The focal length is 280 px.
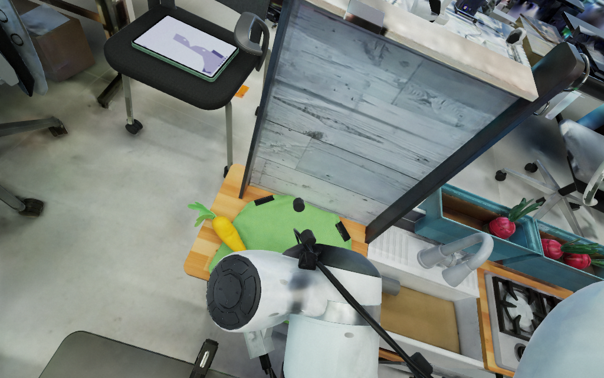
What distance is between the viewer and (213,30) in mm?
1124

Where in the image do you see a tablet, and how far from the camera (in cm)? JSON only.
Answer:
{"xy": [201, 46], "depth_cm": 103.2}

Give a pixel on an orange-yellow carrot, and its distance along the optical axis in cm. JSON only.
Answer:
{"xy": [228, 231], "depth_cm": 60.3}

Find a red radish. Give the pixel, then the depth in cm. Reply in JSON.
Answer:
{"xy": [550, 251], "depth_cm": 66.7}

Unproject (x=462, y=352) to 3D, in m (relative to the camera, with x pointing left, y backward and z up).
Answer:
(-0.413, -0.727, -0.419)

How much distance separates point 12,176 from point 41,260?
38.2 cm

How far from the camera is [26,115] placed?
4.061 feet

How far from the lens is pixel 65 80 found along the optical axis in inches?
54.25

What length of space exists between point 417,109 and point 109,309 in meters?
1.14

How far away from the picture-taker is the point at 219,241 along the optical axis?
620 mm

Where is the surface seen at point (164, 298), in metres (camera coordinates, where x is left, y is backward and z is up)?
(0.503, -1.038, -0.402)

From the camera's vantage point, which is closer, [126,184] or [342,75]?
[342,75]

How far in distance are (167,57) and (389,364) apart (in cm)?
132.9

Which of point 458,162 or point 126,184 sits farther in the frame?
point 126,184

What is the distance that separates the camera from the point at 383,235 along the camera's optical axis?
0.75m

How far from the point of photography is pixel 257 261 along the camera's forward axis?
27.1 centimetres

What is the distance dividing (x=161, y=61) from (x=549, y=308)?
139.1 cm

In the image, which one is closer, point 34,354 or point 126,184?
point 34,354

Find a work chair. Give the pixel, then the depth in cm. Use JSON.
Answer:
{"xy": [590, 168], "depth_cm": 146.9}

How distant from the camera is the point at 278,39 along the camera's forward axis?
1.189 feet

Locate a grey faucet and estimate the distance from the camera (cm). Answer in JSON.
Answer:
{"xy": [455, 279], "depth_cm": 56.5}

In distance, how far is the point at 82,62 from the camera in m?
1.41
